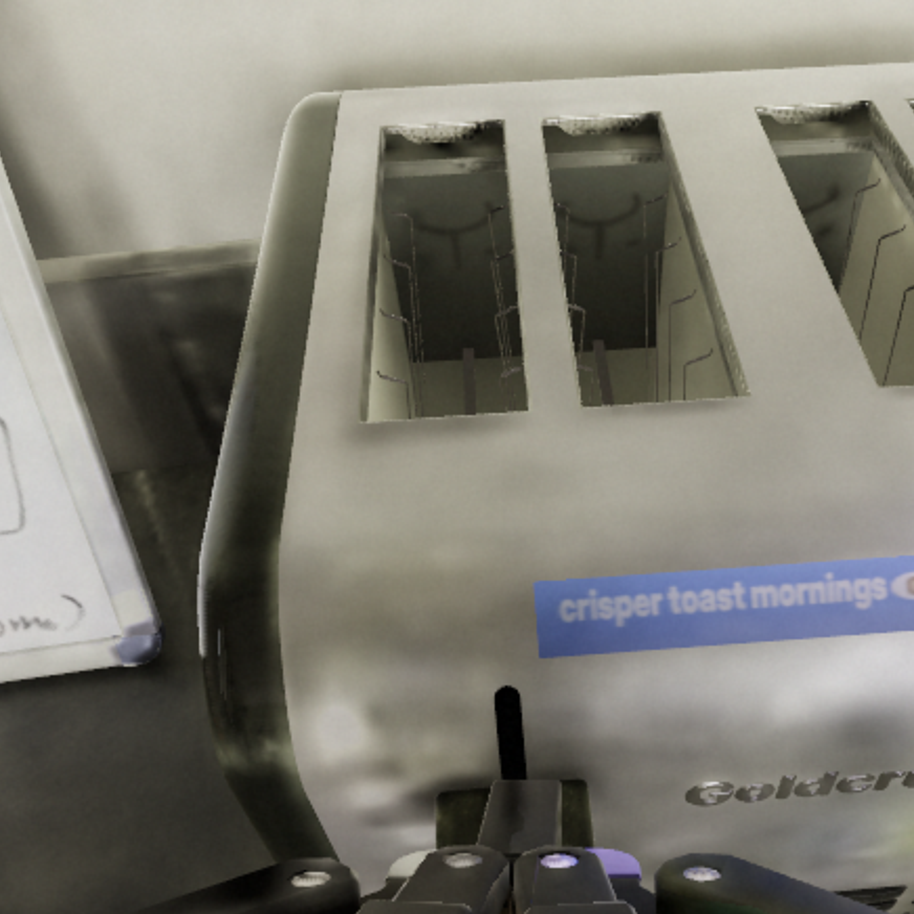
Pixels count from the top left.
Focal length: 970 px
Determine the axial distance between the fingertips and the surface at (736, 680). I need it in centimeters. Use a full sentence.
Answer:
The surface at (736, 680) lies ahead of the gripper tips, along the gripper axis, by 1.3 centimeters.
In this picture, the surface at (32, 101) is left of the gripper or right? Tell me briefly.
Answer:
Measured against the claw, the surface at (32, 101) lies left.
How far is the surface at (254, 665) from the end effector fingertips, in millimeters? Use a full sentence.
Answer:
The gap between the jaw tips and the surface at (254, 665) is about 59 millimeters.
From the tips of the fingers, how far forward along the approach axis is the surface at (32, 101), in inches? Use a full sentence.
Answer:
The axial distance from the jaws to the surface at (32, 101) is 7.1 inches.
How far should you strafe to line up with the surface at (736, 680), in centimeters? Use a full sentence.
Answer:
Centering the tool tip on the surface at (736, 680) calls for a sideways translation of 3.9 centimeters right.
